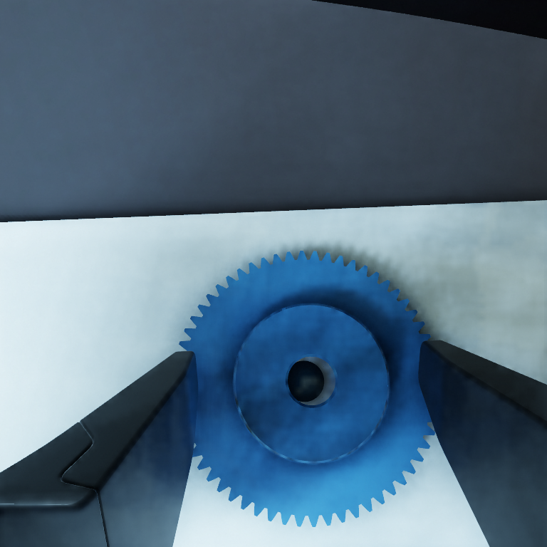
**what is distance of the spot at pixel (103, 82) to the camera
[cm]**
15.0cm.

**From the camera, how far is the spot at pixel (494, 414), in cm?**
7.9cm.

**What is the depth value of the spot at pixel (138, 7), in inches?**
6.1in.

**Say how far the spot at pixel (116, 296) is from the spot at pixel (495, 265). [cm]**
10.0cm.

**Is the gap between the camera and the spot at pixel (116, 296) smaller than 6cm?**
No.

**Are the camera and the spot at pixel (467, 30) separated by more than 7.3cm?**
Yes.

